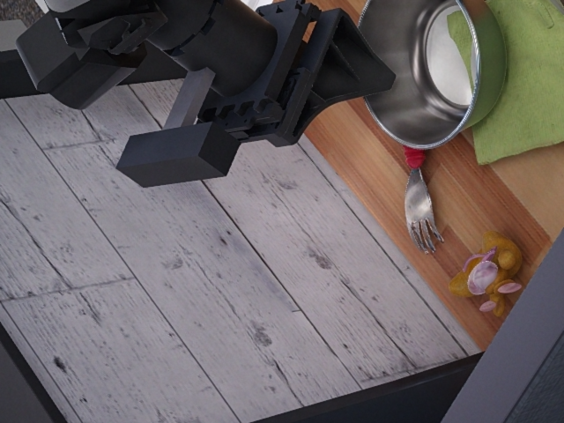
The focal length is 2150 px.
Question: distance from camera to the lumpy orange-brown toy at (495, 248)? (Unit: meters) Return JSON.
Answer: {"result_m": 1.42}

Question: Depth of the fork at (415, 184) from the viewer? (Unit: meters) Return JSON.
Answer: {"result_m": 1.50}

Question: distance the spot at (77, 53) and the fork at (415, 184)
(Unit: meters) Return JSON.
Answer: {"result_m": 0.28}

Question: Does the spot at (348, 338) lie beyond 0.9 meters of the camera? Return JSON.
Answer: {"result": true}

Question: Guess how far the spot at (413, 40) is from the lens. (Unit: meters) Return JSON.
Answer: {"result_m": 1.48}

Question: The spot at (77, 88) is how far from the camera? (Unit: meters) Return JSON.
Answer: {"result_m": 1.38}

